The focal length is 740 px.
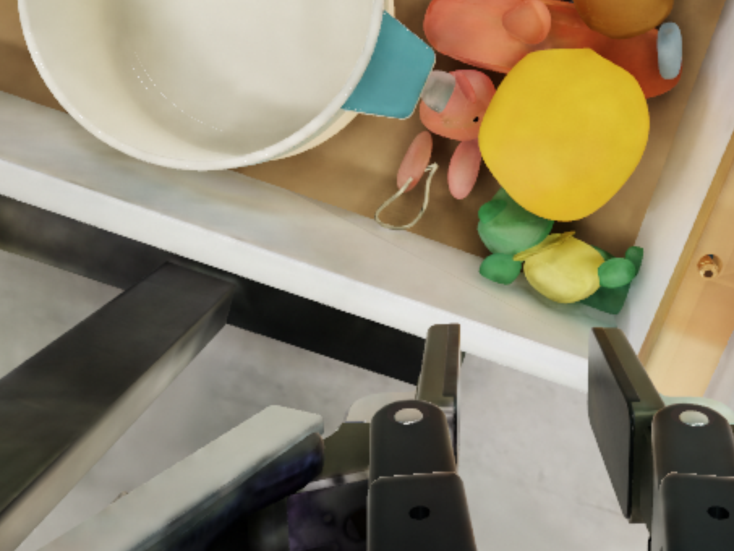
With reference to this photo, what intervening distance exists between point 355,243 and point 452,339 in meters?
0.14

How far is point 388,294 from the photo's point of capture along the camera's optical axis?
0.26 m

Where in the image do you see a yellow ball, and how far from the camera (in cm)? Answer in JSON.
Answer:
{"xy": [553, 102], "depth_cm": 24.2}

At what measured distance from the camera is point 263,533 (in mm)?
114

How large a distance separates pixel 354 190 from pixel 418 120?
0.04 metres

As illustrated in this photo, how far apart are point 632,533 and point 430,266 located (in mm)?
757

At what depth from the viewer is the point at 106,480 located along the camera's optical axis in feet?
3.35

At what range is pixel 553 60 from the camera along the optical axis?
250 millimetres

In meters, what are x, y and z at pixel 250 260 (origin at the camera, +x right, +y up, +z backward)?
(-0.037, 0.007, -0.262)

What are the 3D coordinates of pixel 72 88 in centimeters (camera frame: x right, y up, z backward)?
(-10.0, 6.7, -27.2)

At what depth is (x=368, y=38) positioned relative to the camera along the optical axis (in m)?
0.24

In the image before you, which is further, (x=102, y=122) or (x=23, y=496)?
(x=23, y=496)

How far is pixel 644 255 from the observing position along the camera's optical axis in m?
0.28

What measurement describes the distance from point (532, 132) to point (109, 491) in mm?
915

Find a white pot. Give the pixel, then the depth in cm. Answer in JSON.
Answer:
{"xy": [172, 55], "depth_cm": 31.4}

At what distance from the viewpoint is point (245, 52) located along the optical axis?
1.013 ft

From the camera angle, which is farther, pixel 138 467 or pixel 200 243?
pixel 138 467

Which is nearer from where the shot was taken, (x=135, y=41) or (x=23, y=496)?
(x=135, y=41)

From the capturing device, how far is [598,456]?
88.2 cm
